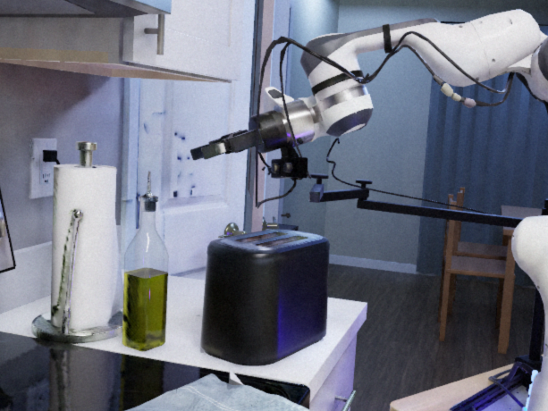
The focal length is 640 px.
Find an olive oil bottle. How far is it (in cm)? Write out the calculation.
Location: (149, 255)
Edge pixels: (143, 350), (148, 211)
Size in pixels = √((148 − 143)² + (350 − 211)²) = 139 px
Actual size ≈ 23.4 cm
Distance = focal length × actual size / size in pixels = 640 × 23.4 / 139 = 107.7 cm
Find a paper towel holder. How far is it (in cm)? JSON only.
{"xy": [81, 335], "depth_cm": 109.4}
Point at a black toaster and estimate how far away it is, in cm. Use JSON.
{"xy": [243, 328], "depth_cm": 103.4}
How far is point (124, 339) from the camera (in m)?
1.09
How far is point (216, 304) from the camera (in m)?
1.06
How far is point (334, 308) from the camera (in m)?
1.39
